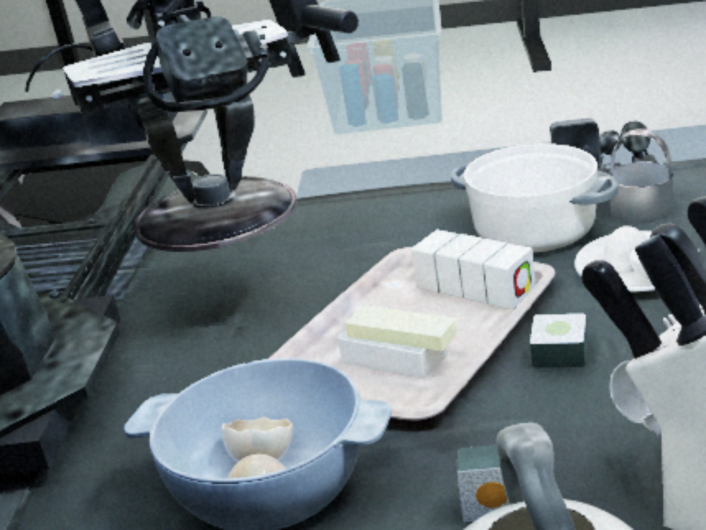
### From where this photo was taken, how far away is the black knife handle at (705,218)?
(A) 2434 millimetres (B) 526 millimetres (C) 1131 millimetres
(B) 526 millimetres

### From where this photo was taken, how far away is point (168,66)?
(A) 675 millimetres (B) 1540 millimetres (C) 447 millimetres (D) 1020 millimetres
(A) 675 millimetres

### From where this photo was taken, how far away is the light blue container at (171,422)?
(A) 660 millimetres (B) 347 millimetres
(A) 660 millimetres

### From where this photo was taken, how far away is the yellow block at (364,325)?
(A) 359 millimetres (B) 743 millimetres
(B) 743 millimetres

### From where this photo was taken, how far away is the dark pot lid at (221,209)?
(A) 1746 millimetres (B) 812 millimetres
(B) 812 millimetres

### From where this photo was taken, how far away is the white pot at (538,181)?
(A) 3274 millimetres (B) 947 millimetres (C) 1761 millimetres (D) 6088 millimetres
(B) 947 millimetres

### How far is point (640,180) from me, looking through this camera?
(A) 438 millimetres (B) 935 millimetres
(B) 935 millimetres

